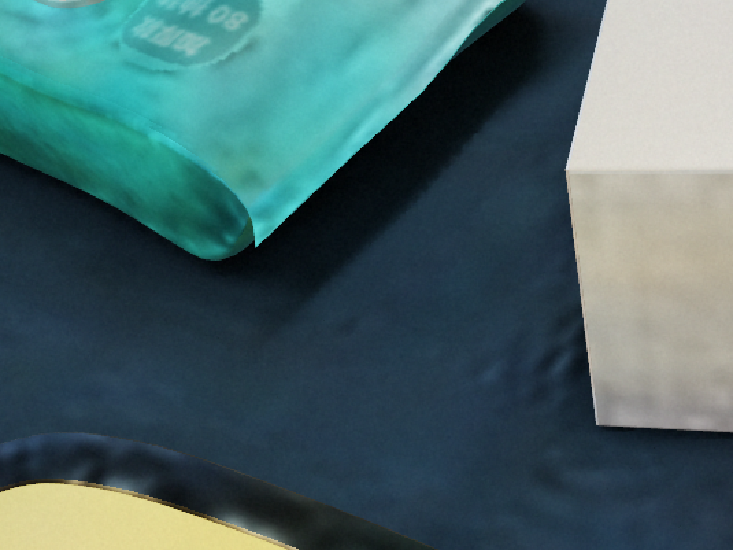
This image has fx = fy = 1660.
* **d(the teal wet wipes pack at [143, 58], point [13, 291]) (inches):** 2.2
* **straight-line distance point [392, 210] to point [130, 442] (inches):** 2.6
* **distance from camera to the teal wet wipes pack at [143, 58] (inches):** 11.0
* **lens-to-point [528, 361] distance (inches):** 10.4
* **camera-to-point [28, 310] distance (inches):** 11.8
